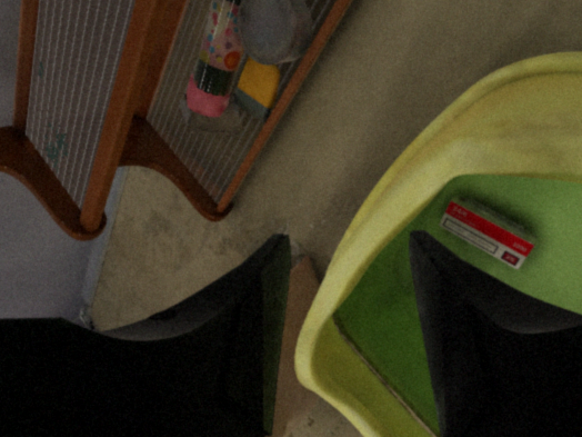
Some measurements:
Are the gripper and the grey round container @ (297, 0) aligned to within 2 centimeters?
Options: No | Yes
No
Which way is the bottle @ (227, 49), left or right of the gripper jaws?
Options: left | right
left
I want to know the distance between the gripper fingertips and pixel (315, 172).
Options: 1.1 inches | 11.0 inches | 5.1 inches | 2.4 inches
11.0 inches
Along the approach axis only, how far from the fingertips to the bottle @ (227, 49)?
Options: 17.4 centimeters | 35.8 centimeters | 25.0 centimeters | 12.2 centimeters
25.0 centimeters
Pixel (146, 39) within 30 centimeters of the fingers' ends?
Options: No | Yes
Yes
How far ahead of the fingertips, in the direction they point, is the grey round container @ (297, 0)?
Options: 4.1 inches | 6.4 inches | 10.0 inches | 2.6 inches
10.0 inches
